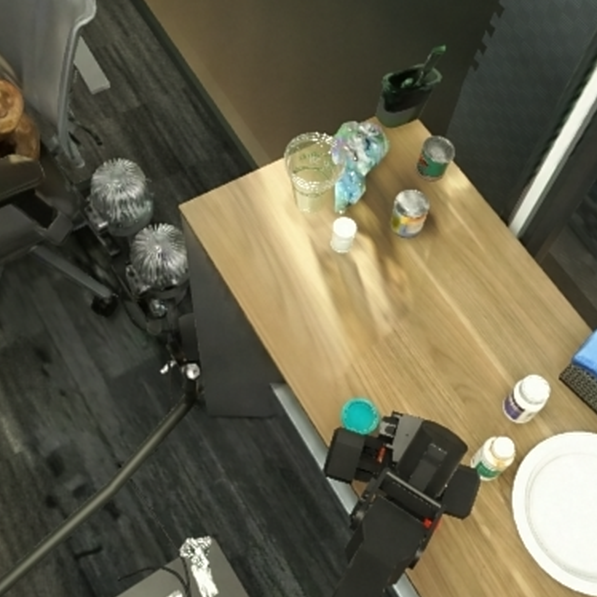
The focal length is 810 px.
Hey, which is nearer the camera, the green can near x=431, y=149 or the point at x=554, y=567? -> the point at x=554, y=567
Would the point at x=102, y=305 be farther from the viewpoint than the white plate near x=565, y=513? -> yes
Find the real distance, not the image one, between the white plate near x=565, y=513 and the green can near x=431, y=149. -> 0.59 meters
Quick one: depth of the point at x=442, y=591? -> 1.07 meters
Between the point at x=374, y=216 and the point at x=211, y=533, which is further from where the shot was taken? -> the point at x=211, y=533
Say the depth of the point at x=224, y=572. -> 1.21 meters
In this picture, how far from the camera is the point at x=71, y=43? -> 1.60 meters
